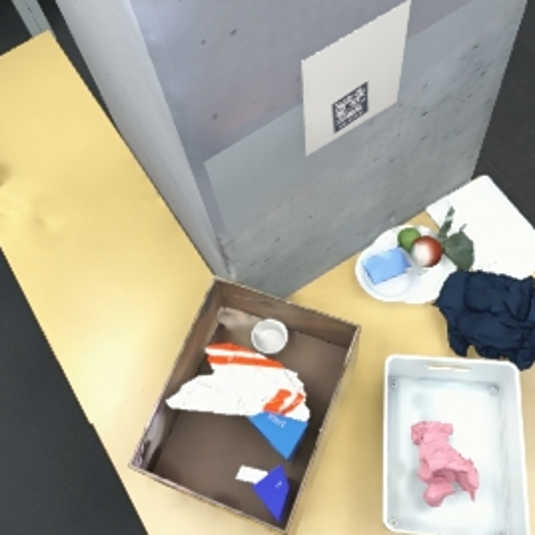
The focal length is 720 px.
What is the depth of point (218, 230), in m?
1.485
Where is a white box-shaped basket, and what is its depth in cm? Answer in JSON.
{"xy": [482, 422], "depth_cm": 173.0}
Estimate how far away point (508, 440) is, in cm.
166.5
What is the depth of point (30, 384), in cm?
274.3
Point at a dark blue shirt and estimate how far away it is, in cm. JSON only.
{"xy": [486, 318], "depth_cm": 172.8}
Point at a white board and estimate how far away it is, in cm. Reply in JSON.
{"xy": [510, 244], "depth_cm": 191.6}
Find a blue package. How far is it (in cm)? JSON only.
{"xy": [282, 426], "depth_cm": 157.5}
